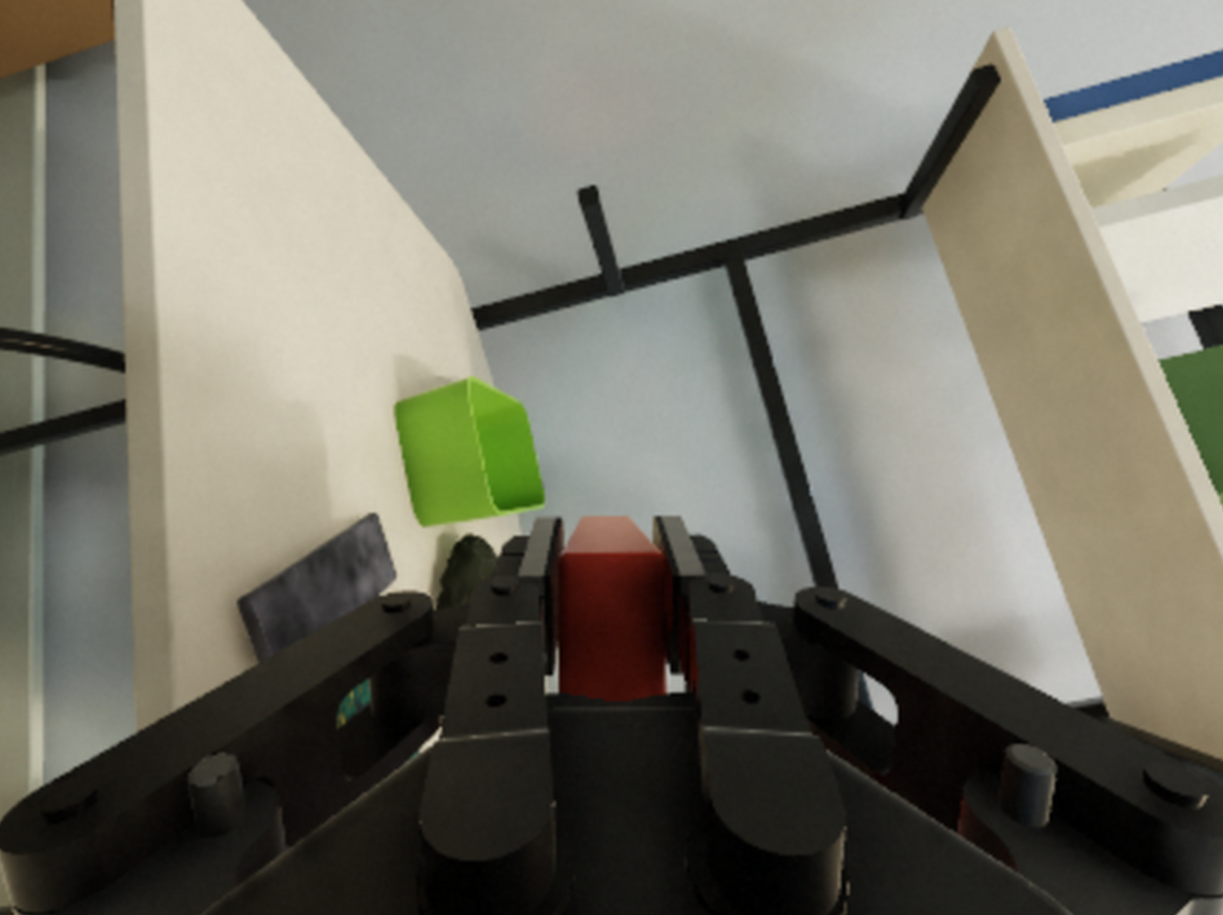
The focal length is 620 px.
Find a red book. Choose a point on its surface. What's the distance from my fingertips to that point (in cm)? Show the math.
Where the fingertips would meet: pixel (609, 567), depth ≈ 15.3 cm
Red book: pixel (600, 642), depth ≈ 13.0 cm
Forward = object depth − fingertip depth = 13.0 − 15.3 = -2.3 cm
Right of the fingertips ≈ -0.2 cm
Down from the fingertips ≈ 1.2 cm
Distance = √(forward² + right² + down²) = √((-2.3)² + (-0.2)² + 1.2²) = 2.6 cm
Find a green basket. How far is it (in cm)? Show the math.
Position in the image: (451, 428)
Edge pixels: (454, 381), (481, 518)
Size in the image = √((481 − 454)² + (518 − 381)²) = 140 px
True size ≈ 9.4 cm
Depth = focal length × true size / size in the image = 620 × 9.4 / 140 = 41.6 cm
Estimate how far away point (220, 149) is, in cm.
30.0
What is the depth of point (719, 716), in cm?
7.1
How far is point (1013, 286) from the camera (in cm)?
52.5
